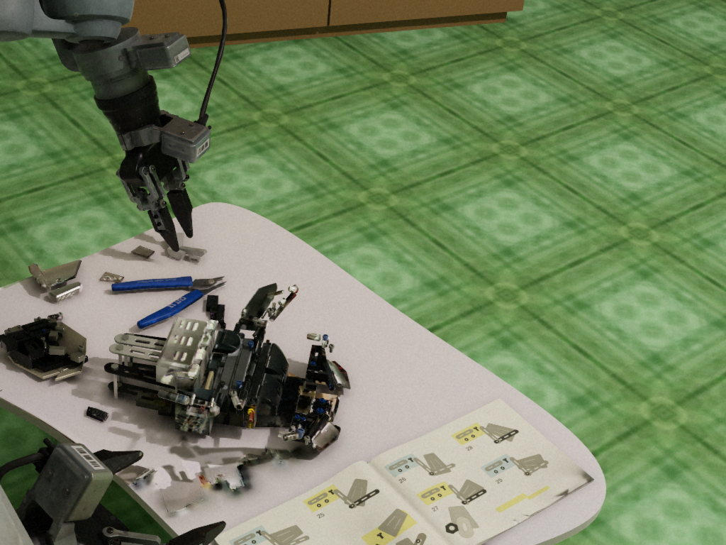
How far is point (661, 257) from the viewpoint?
79.41 inches

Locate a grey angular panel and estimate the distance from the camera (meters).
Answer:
(42, 278), 1.369 meters

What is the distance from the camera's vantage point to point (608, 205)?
6.987 ft

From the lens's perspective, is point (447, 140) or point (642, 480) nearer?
point (642, 480)

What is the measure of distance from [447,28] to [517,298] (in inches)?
37.00

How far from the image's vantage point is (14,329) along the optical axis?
127.9cm

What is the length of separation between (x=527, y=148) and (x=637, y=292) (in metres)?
0.44

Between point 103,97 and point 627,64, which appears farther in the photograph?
point 627,64

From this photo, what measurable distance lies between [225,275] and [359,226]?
600mm

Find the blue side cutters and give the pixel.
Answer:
(177, 305)

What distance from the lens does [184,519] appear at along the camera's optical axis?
1132mm

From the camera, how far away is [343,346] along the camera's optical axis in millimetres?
1350

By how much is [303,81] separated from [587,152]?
56.6cm

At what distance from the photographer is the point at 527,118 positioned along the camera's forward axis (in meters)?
2.35

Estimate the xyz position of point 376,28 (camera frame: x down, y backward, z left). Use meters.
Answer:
(-0.515, -2.585, -0.029)

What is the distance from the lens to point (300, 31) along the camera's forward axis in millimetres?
2525

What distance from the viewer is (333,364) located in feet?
4.25

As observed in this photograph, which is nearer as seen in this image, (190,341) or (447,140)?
(190,341)

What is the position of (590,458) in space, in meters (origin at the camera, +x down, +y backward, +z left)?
(0.189, -1.244, -0.231)
